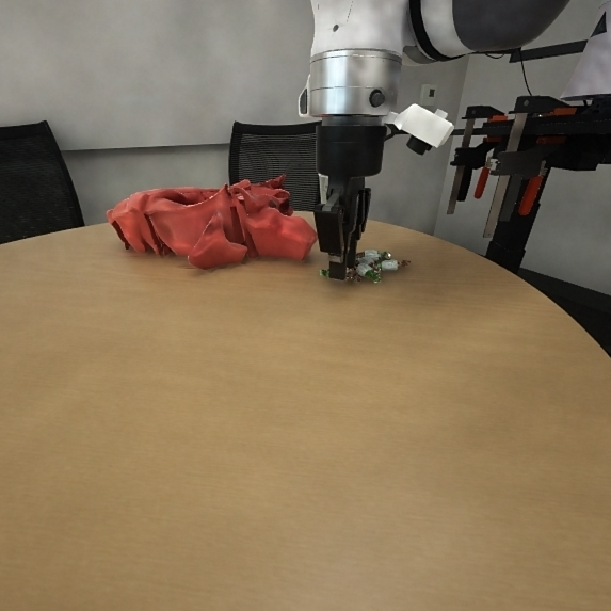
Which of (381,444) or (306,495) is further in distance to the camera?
(381,444)

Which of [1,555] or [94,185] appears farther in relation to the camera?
[94,185]

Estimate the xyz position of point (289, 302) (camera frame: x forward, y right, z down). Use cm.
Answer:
(34.6, -1.8, -0.4)

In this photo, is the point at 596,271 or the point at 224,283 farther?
the point at 596,271

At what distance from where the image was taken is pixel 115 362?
26.3 centimetres

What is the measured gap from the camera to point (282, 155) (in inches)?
41.51

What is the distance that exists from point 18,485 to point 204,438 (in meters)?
0.102

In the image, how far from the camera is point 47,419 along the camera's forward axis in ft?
0.694

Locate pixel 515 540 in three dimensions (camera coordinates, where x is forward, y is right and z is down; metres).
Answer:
(0.138, 0.104, 0.116)

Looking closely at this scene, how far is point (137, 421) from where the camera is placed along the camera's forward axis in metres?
0.207

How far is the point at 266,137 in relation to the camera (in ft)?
3.549

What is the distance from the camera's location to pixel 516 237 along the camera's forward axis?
674mm

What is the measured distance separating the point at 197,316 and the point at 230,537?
0.732 ft

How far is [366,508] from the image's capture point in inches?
6.05

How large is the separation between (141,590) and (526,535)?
184 millimetres

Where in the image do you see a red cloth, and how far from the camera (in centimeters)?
[162, 222], 43.1 centimeters

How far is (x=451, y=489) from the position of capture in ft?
0.523

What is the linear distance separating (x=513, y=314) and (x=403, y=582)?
287mm
